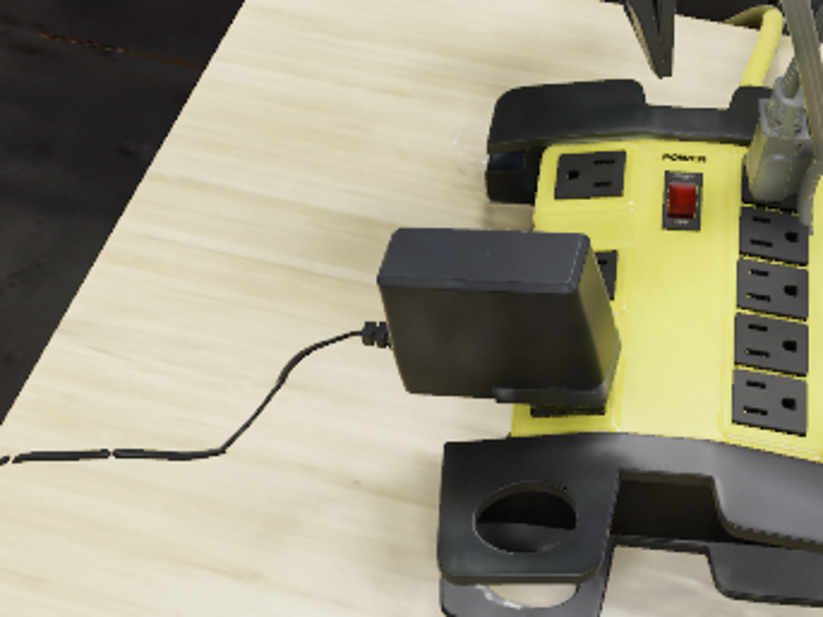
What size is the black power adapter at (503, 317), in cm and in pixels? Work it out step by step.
Real size: about 8.5 cm
Edges: (384, 309), (616, 325)
Apparent size = sqrt((616 - 384)^2 + (325 - 309)^2) = 233 px
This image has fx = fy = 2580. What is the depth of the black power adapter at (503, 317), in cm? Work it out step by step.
Distance = focal length * real size / apparent size = 2580 * 8.5 / 233 = 94.1 cm
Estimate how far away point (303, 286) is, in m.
1.055
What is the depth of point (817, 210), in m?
1.024
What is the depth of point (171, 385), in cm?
101.7
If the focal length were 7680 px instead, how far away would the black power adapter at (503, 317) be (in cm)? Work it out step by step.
Distance = focal length * real size / apparent size = 7680 * 8.5 / 233 = 280.2 cm
